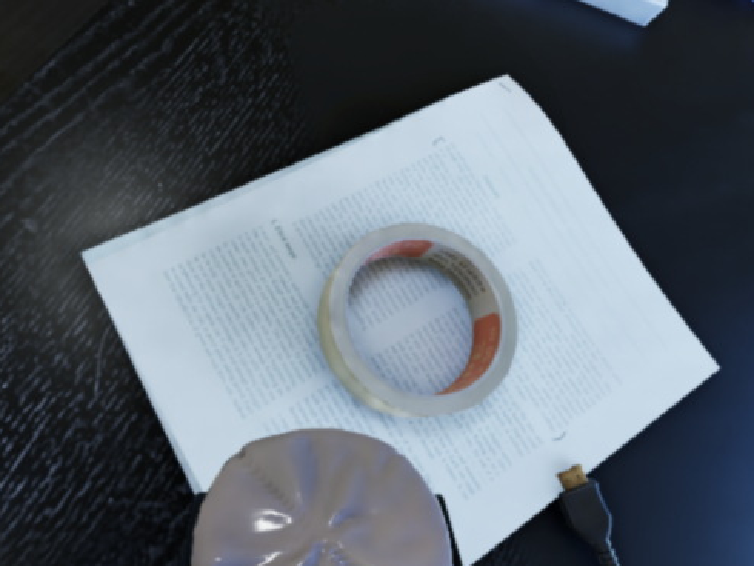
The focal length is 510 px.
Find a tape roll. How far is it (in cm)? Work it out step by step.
Location: (485, 357)
Edges: (316, 320), (516, 320)
Size in the image = 516 - 316 = 200 px
Real size ~ 9.8 cm
Distance from the camera = focal length * real size / size in the image = 510 * 9.8 / 200 = 25.0 cm
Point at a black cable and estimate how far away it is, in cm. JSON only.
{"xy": [585, 497], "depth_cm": 25.5}
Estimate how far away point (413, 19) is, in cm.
33.5
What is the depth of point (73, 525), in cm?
22.5
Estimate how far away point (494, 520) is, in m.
0.251
